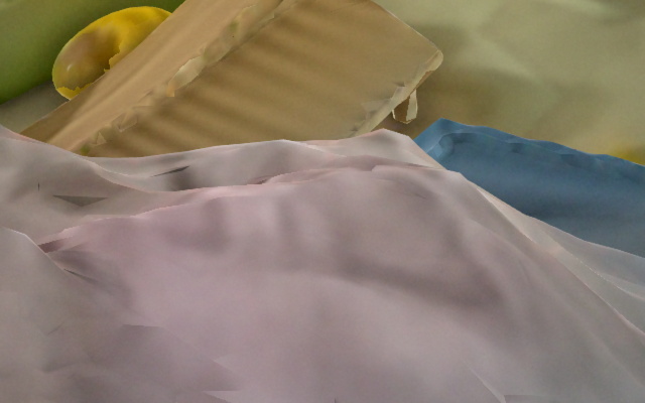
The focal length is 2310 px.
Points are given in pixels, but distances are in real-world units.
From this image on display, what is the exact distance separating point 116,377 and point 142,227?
0.166 ft

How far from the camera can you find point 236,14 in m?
0.726

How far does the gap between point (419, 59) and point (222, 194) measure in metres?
0.229

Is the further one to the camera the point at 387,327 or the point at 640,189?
the point at 640,189

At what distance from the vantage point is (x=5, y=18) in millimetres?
749

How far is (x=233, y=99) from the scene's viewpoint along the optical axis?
710 millimetres

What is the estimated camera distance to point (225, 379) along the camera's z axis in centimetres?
43.4

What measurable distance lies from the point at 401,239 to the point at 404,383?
0.054 m

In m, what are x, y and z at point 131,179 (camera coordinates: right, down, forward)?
(-0.046, -0.005, 0.551)

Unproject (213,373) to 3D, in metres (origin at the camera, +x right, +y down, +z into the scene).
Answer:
(-0.021, 0.032, 0.436)

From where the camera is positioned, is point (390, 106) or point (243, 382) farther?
point (390, 106)

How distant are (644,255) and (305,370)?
0.627ft

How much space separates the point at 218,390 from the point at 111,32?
1.072 feet

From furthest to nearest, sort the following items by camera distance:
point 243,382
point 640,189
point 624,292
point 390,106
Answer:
point 390,106, point 640,189, point 624,292, point 243,382

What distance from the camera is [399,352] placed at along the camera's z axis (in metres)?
0.442

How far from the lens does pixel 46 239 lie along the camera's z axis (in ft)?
1.641

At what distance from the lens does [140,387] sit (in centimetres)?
43.4

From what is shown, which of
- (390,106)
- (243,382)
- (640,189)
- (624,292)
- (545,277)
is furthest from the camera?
(390,106)

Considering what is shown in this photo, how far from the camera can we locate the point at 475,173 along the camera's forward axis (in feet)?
2.170

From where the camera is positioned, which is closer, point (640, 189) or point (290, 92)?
point (640, 189)

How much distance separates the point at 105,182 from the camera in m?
0.533

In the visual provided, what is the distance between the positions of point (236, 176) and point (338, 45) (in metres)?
0.185

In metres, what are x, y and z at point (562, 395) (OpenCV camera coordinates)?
(0.046, 0.037, 0.440)
